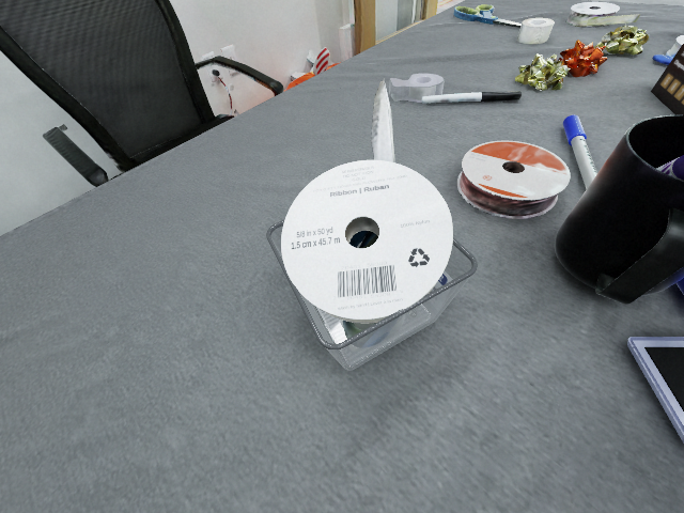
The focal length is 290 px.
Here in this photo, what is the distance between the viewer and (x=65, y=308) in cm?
26.8

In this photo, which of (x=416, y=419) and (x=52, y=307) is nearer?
(x=416, y=419)

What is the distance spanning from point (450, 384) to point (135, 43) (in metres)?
1.191

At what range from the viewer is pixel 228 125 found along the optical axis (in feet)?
1.511

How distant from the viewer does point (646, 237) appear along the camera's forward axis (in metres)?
0.172

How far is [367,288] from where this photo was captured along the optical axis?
154 mm

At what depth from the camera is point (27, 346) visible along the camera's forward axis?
0.804 feet

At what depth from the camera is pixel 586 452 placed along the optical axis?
0.544 ft

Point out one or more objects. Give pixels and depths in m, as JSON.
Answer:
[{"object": "red bow", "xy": [584, 66], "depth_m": 0.453}, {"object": "gold bow", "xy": [556, 72], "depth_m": 0.425}, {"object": "ribbon spool", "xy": [391, 200], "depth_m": 0.168}]

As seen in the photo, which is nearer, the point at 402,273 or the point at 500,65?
the point at 402,273

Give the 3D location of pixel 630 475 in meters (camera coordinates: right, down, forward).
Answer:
(0.160, 0.121, 0.158)

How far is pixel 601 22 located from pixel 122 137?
1.259m

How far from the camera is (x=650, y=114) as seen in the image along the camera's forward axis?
14.26 inches

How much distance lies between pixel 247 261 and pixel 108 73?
0.962m

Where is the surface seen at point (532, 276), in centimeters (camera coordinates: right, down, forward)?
(15.9, 1.6, 23.8)

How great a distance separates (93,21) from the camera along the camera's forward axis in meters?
0.774

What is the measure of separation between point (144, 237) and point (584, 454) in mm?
412
